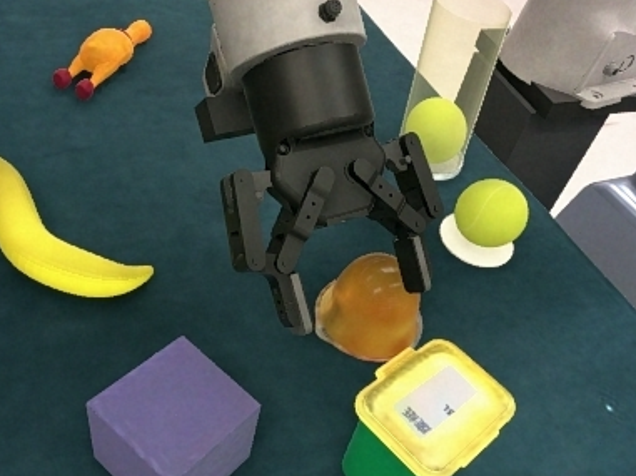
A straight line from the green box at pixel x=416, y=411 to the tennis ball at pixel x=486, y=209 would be 247 mm long.
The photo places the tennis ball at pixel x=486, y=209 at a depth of 563 mm.
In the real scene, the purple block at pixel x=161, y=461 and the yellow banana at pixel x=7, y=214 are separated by 250 mm, point to point.
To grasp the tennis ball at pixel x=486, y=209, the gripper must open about 63 mm.
